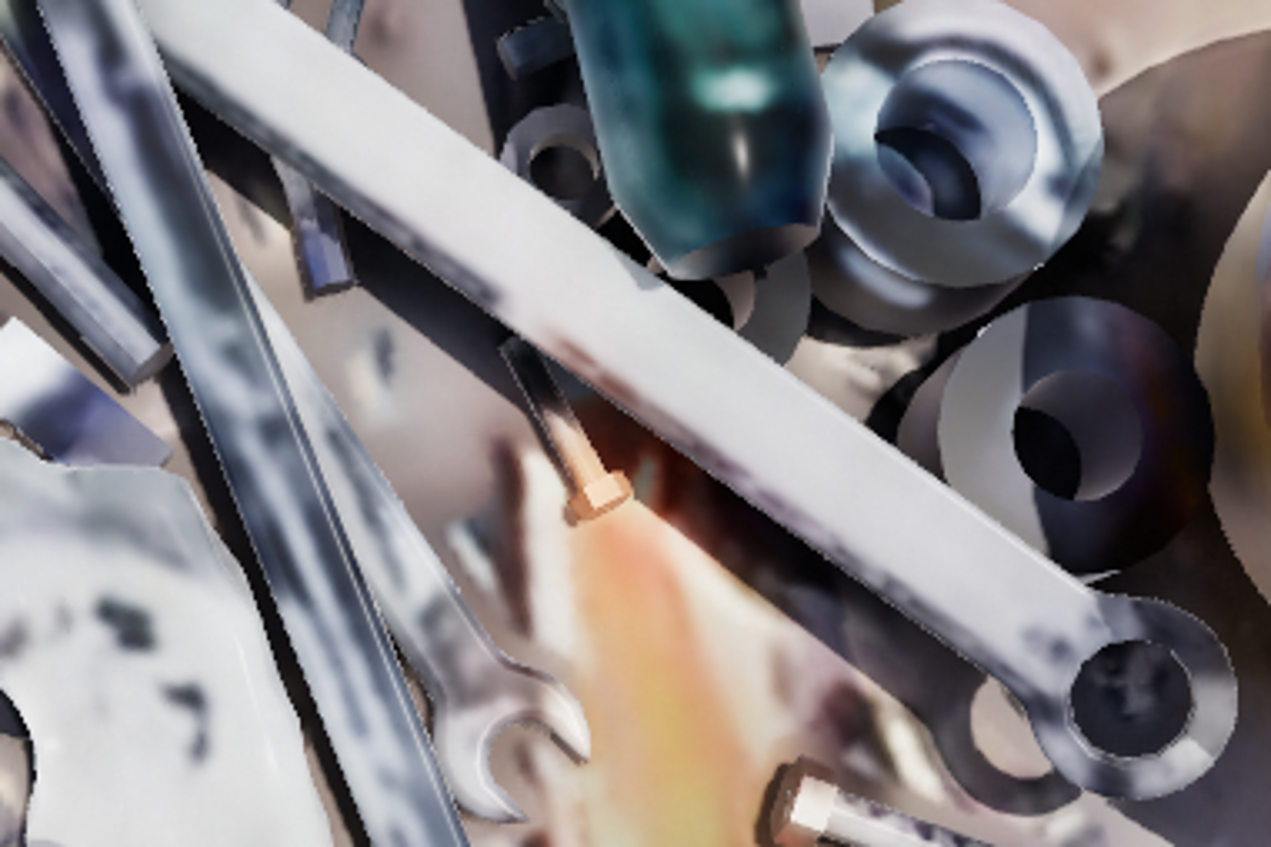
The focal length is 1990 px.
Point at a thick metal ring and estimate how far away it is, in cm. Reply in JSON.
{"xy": [1122, 361], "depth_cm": 24.6}
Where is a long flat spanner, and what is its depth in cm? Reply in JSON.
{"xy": [748, 421], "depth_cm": 24.2}
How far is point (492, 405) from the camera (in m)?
0.262
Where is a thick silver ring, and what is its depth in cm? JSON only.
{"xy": [965, 81], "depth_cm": 25.1}
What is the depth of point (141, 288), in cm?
26.0
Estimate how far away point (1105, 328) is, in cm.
24.6
